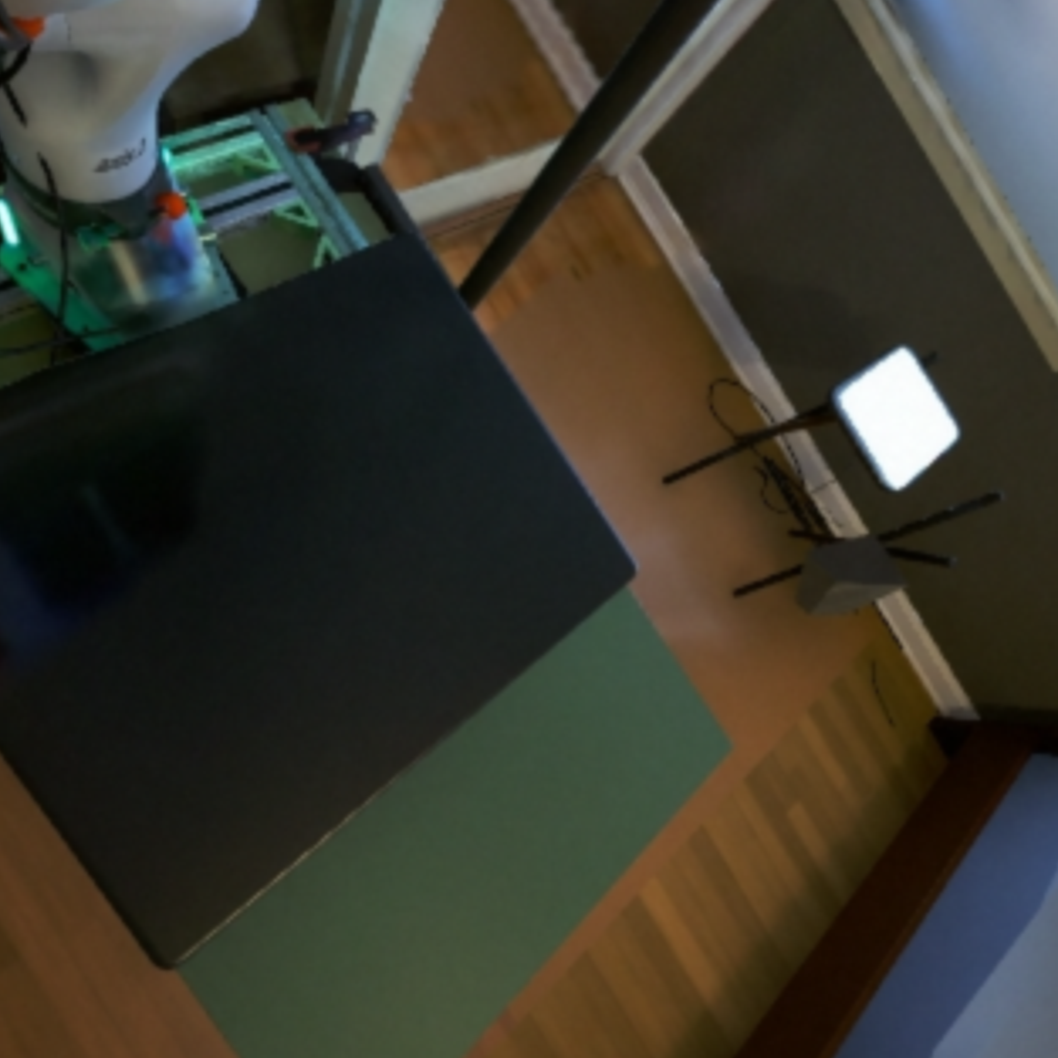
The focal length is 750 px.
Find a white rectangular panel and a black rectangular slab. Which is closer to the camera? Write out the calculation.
White rectangular panel: at (897, 424), depth: about 149.8 cm
Black rectangular slab: at (316, 501), depth: about 66.2 cm
Comparison: 66.2 < 149.8
Closer to the camera: black rectangular slab
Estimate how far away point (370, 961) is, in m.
0.741
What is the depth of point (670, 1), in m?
0.479
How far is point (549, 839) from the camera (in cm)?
84.7
